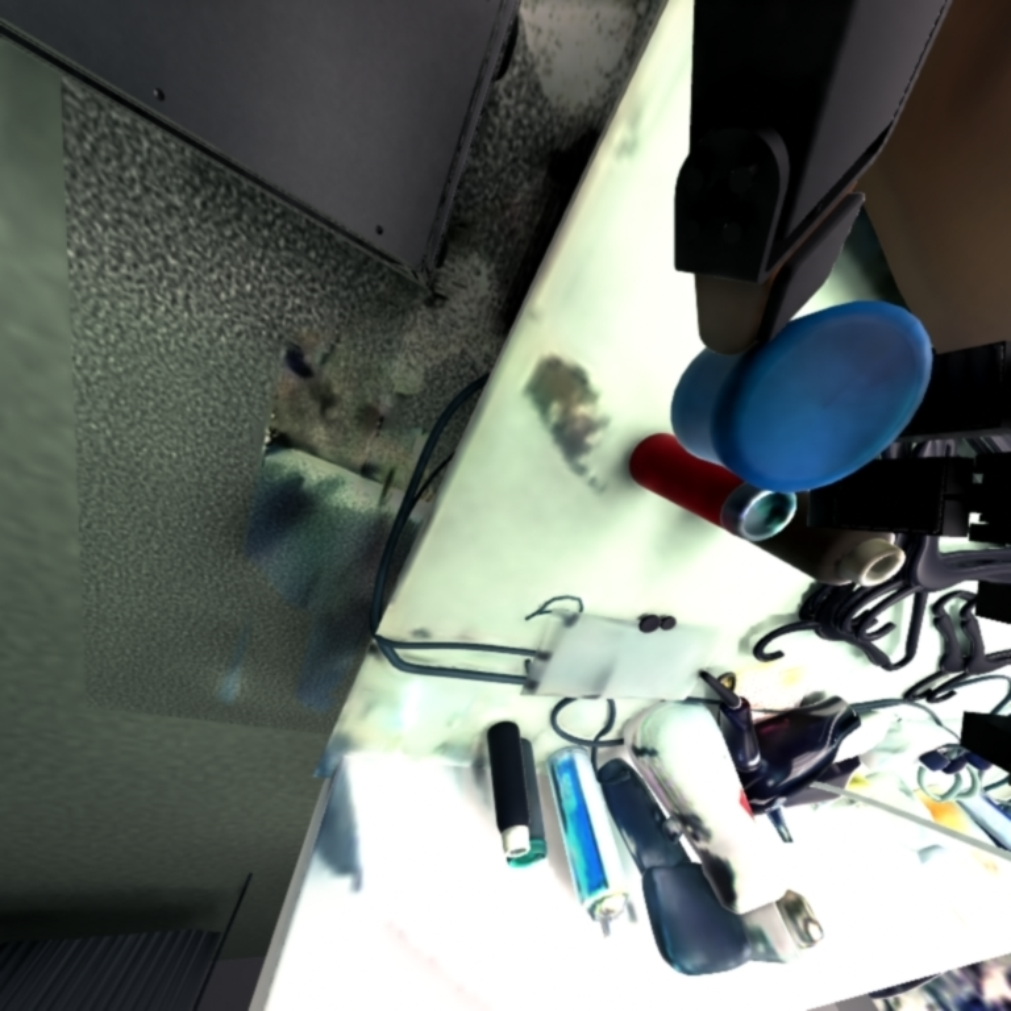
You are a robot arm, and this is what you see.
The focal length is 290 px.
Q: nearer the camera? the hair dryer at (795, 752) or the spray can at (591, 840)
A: The spray can is closer.
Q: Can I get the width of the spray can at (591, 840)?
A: I'd say 0.055 m.
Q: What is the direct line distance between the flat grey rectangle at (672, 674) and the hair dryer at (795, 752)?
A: approx 0.237 m
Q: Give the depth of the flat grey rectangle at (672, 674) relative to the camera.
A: Looks like 0.337 m.
